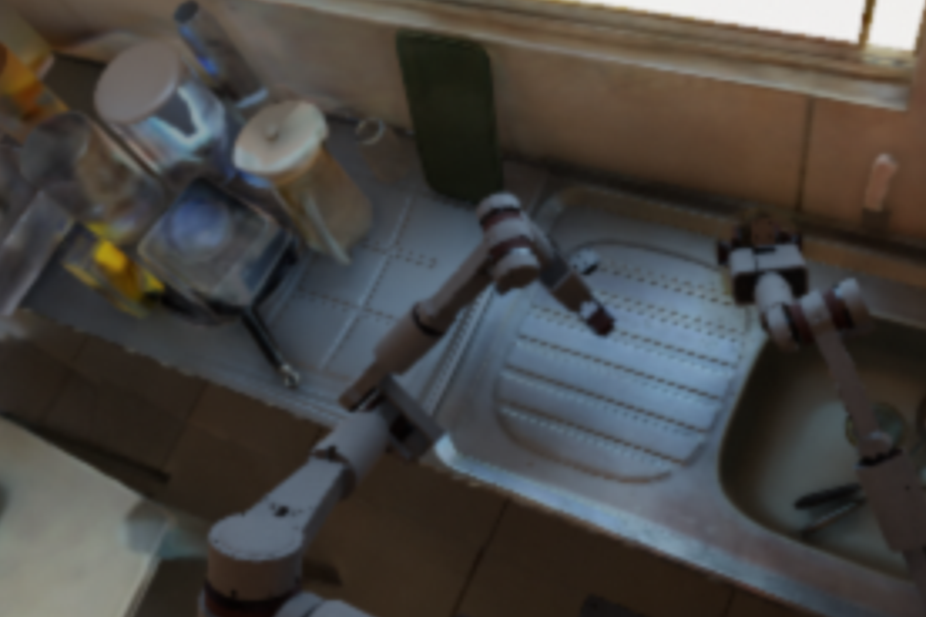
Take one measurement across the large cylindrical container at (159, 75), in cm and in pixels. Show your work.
Real size ≈ 17.5 cm
Edge pixels: (137, 154), (207, 84)
Apparent size = √((207 − 137)² + (154 − 84)²) = 99 px
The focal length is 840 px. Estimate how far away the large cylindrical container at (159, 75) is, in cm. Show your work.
Depth = focal length × real size / apparent size = 840 × 17.5 / 99 = 148.5 cm
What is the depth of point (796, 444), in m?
1.263
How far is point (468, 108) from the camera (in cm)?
126.8
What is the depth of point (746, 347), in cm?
120.9
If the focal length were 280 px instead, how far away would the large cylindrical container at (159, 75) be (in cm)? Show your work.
Depth = focal length × real size / apparent size = 280 × 17.5 / 99 = 49.5 cm
